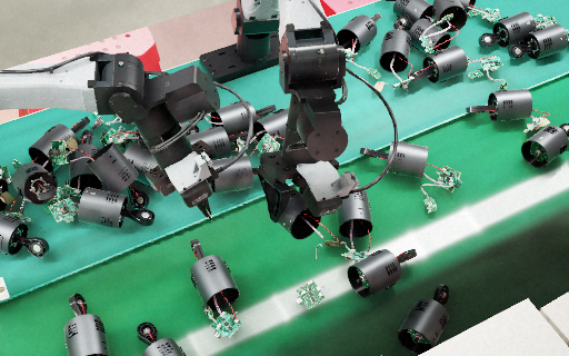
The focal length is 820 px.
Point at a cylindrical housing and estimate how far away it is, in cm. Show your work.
Location: (213, 285)
Opposite edges: (199, 294), (233, 280)
Size in the image = sqrt((233 - 199)**2 + (294 - 280)**2) = 37 px
Actual size ~ 5.5 cm
Depth = focal length * actual size / size in the image = 820 * 5.5 / 37 = 121.9 cm
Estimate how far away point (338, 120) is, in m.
1.059
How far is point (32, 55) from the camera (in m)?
0.872
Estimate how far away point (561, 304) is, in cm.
86.5
